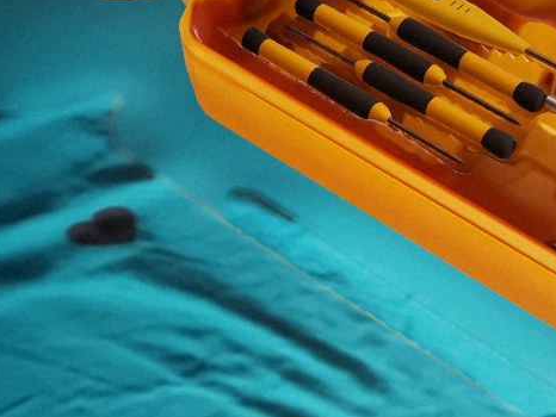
### In this photo, does the spot at 550,117 lie less than 200 centimetres from the point the shot was taken from? Write 1 for yes and 0 for no.
1

### Depth of the small precision screwdriver at 396,87 from the viewer?
80.7 centimetres or so.

### Checking: how far is the spot at 369,204 from my camera right now?
The depth is 76.1 centimetres.

### What distance is the spot at 320,118 from the camera at?
Approximately 75.1 centimetres.

### Depth to the spot at 340,187, please.
I'd say 77.0 centimetres.

### is the spot at 411,185 more distant from the lens than the spot at 545,17
Write 1 for yes and 0 for no.
0

### Give me the range from the camera to the spot at 352,160.
Roughly 74.8 centimetres from the viewpoint.

